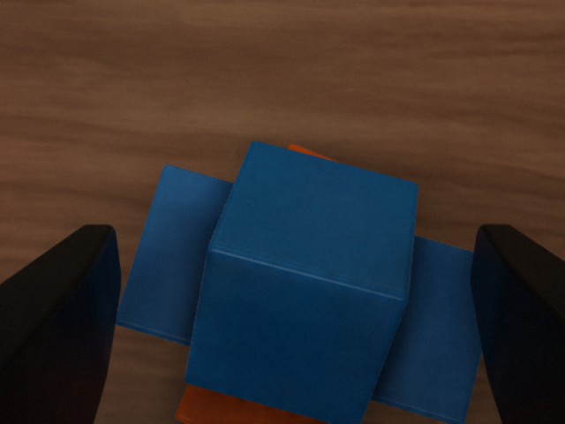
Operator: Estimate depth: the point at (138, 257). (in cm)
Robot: approx. 13 centimetres
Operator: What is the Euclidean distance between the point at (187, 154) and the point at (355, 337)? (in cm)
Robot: approx. 9 centimetres
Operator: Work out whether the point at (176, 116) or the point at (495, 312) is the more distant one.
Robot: the point at (176, 116)
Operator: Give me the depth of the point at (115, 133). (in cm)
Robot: approx. 20 centimetres
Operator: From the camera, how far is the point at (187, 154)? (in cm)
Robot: approx. 19 centimetres
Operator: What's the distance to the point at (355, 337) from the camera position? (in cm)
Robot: approx. 11 centimetres
